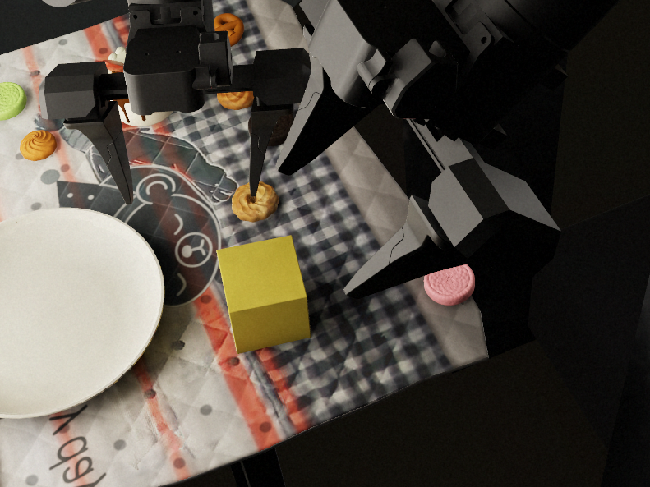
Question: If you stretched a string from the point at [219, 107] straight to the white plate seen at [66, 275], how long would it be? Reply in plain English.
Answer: The real-world distance between the point at [219, 107] and the white plate seen at [66, 275] is approximately 8.5 in.

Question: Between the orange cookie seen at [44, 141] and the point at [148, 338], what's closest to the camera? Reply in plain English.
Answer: Comparing the orange cookie seen at [44, 141] and the point at [148, 338], the smaller distance from the camera belongs to the point at [148, 338].

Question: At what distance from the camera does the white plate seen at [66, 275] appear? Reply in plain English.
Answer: The white plate seen at [66, 275] has a depth from the camera of 37.4 in.

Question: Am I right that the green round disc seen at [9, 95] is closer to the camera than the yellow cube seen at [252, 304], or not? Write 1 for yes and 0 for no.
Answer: 0

